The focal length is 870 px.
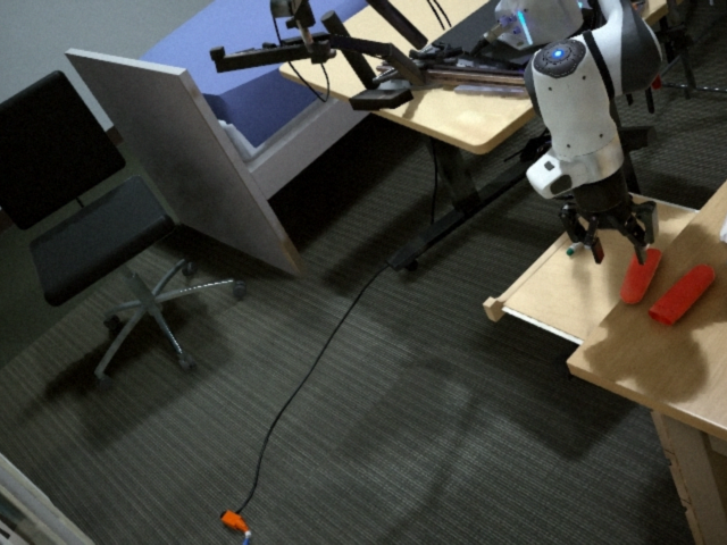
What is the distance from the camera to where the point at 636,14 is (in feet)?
3.82

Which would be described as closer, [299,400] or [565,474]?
[565,474]

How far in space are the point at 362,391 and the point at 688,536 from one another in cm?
103.4

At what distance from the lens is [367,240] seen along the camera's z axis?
3128mm

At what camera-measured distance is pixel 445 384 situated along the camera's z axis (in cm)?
243.0

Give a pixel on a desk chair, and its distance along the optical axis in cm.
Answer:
(125, 223), 288.7 cm

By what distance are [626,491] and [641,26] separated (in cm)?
116.8

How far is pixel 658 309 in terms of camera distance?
1.25 m

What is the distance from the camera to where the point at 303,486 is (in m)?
2.37

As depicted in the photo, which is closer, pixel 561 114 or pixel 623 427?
pixel 561 114

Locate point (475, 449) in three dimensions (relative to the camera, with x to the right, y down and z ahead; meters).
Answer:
(0.287, 0.453, 2.215)

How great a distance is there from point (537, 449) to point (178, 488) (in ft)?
3.56

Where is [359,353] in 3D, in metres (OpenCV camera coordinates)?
(-0.012, 0.251, 2.682)

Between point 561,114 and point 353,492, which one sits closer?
point 561,114

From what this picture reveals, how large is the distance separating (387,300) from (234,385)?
1.863ft

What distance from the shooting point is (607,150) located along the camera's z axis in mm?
1141

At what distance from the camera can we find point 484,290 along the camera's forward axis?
2.66 metres

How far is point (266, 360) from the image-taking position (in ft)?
9.35
